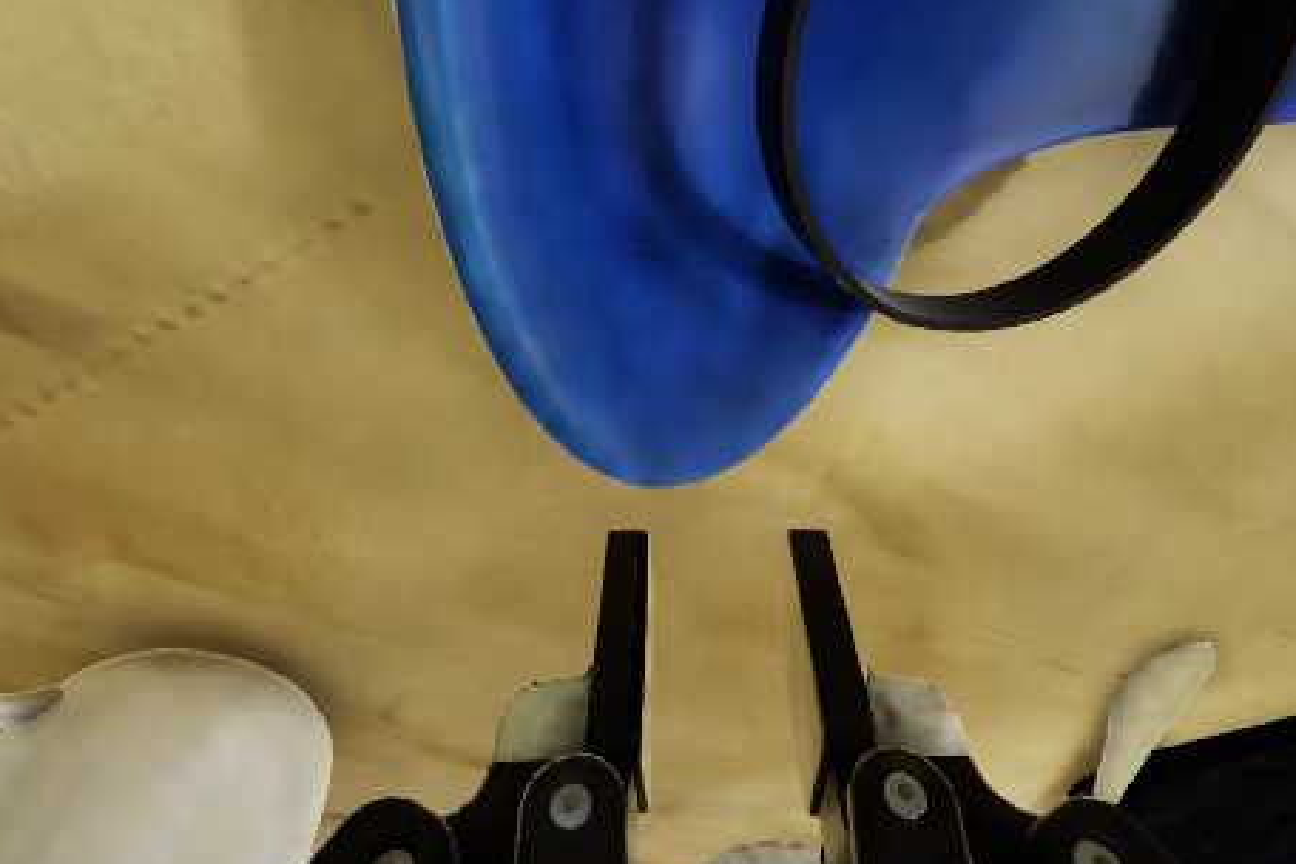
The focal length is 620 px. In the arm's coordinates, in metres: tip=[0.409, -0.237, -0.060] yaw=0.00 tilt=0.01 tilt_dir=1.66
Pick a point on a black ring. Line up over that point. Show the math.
Black ring: at (1217, 123)
Where the gripper would land: (708, 464)
Error right in the picture ≈ 0.057 m
Error up in the picture ≈ 0.070 m
Picture right, in the arm's axes = (cos(yaw), sin(yaw)) = (cos(0.00), sin(0.00)) = (1.000, 0.000)
Picture up, in the arm's axes = (-sin(yaw), cos(yaw)) = (0.000, 1.000)
Move = error right · picture right + error up · picture up = 0.057 · (1.000, 0.000) + 0.070 · (0.000, 1.000) = (0.057, 0.070) m
Target = tip + move = (0.409, -0.237) + (0.057, 0.070) = (0.466, -0.167) m
Length of the move = √(0.057² + 0.070²) = 0.090 m
Lined up before moving (within 0.02 m)? 0.090 ≥ 0.02, so no
